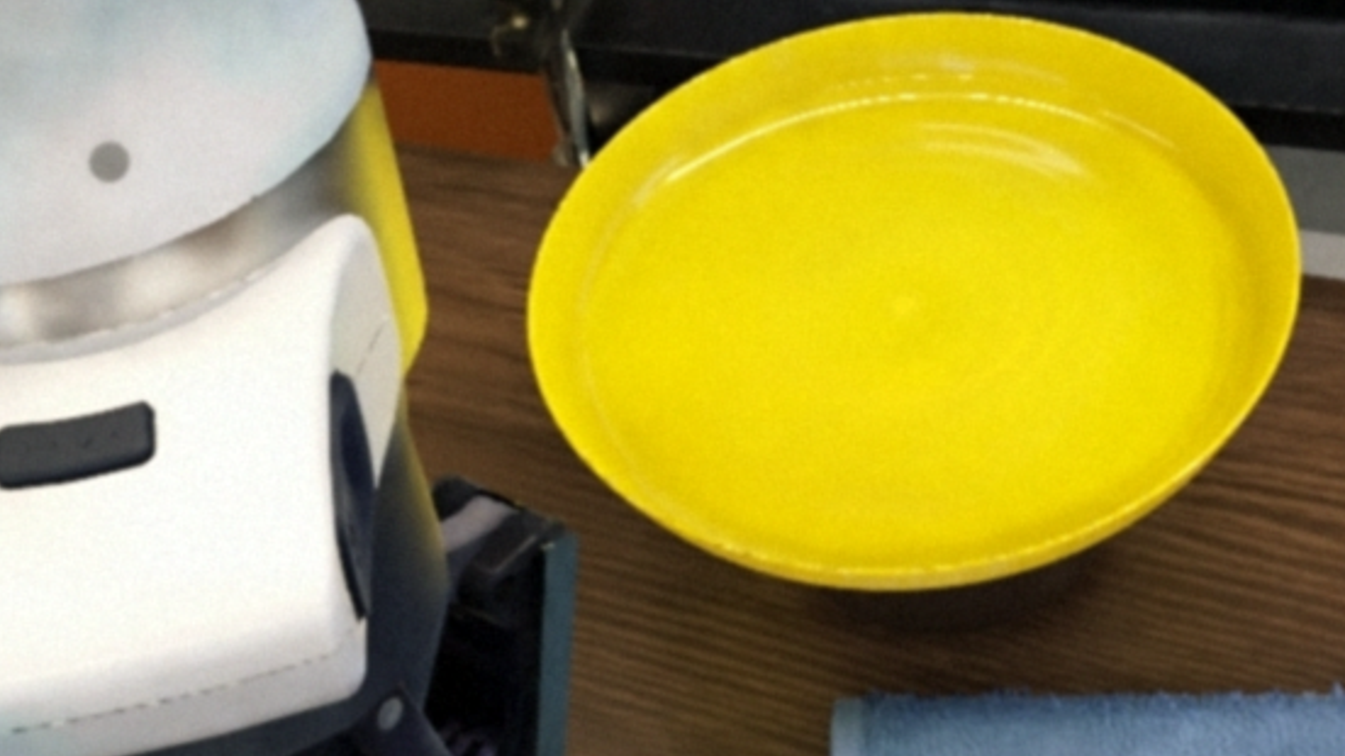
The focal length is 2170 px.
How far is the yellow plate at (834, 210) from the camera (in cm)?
51.9
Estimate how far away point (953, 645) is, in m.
0.551
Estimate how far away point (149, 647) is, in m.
0.256
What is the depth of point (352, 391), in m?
0.287
